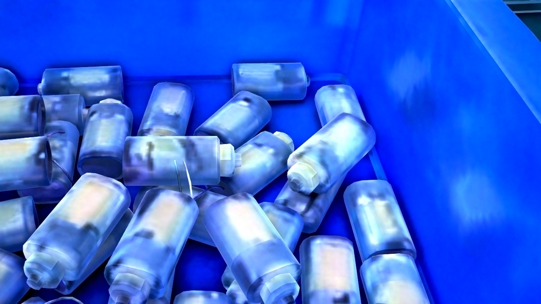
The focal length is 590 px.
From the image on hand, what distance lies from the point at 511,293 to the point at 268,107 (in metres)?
0.105

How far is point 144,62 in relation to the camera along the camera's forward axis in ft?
0.708

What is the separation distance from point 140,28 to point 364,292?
0.119 metres

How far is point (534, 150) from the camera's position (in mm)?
110

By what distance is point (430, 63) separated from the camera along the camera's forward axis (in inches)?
6.09

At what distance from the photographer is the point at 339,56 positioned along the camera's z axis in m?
0.225

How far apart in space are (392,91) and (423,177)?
34 millimetres

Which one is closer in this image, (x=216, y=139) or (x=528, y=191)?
(x=528, y=191)

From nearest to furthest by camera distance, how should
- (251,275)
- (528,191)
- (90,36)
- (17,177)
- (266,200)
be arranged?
(528,191) → (251,275) → (17,177) → (266,200) → (90,36)

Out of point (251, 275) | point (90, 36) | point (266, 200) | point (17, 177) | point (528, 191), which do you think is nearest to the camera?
point (528, 191)

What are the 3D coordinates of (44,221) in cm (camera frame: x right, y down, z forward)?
(-5.4, 1.7, 14.1)

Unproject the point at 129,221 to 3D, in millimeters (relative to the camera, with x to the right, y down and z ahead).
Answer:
(-38, 19, 159)

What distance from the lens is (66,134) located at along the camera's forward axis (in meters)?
0.181

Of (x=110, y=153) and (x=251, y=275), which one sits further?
(x=110, y=153)

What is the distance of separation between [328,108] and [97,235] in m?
0.091

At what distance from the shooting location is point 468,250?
13.5 cm

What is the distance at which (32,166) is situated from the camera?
155mm

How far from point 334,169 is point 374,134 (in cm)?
2.1

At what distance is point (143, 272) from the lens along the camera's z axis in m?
0.131

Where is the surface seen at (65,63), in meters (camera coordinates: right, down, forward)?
(-0.074, -0.032, 0.212)

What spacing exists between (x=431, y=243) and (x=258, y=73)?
0.294 ft

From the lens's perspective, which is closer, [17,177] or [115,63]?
[17,177]

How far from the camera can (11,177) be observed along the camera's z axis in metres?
0.155
